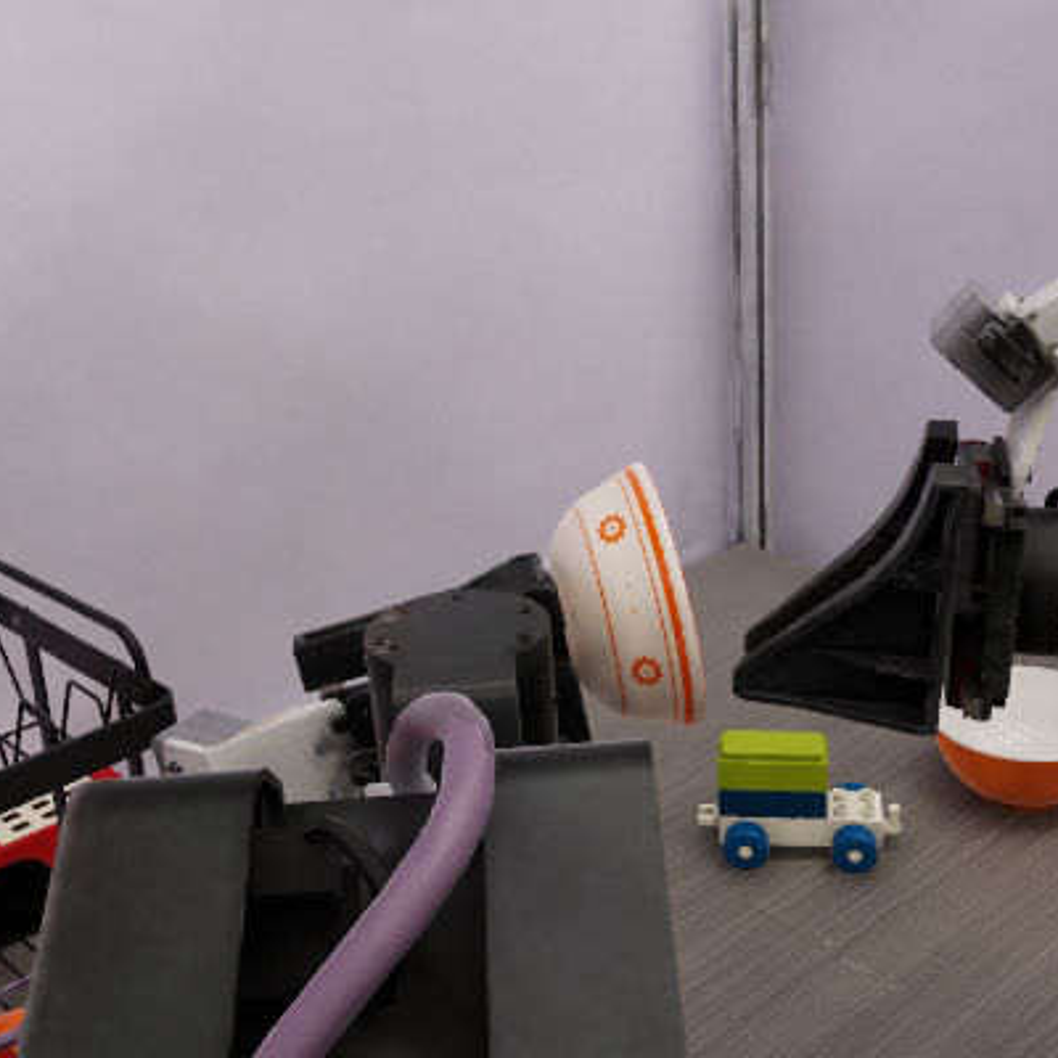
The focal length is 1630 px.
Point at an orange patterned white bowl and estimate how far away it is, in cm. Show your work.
Pixel: (633, 654)
Edges: (590, 492), (658, 721)
Span in pixels = √((658 − 590)² + (721 − 492)²) = 239 px
Real span ≈ 10.0 cm
Depth = focal length × real span / span in pixels = 1630 × 10.0 / 239 = 68.2 cm
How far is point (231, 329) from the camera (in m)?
1.07
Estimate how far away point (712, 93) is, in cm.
130.4
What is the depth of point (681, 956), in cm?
90.1
